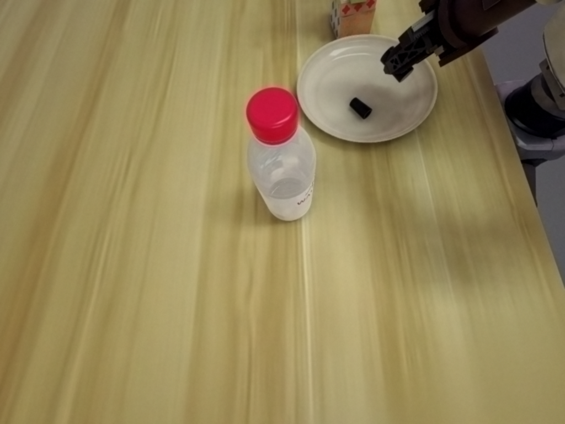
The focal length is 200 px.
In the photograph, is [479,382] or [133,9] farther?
[133,9]

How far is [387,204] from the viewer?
10.40 inches

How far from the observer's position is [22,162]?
0.343m

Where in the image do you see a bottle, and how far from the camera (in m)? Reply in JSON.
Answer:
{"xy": [283, 197], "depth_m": 0.181}

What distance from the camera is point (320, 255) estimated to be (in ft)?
0.836

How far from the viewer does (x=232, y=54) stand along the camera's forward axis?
0.365 meters

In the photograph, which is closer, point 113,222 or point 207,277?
point 207,277

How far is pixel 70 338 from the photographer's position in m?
0.256

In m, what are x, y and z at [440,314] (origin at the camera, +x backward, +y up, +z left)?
(-0.225, -0.114, -0.176)

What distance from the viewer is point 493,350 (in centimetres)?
21.2

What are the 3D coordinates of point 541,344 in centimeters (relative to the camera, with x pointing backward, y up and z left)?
(-20.9, -13.7, -26.8)

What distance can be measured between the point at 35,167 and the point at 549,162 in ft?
6.283

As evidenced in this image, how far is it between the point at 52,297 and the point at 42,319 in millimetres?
27

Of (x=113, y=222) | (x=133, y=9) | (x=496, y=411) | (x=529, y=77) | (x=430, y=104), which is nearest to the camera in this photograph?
(x=496, y=411)

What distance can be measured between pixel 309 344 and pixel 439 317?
0.148 meters

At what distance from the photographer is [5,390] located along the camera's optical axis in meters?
0.247

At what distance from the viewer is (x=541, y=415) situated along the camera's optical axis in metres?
0.194

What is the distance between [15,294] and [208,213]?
28.7 centimetres
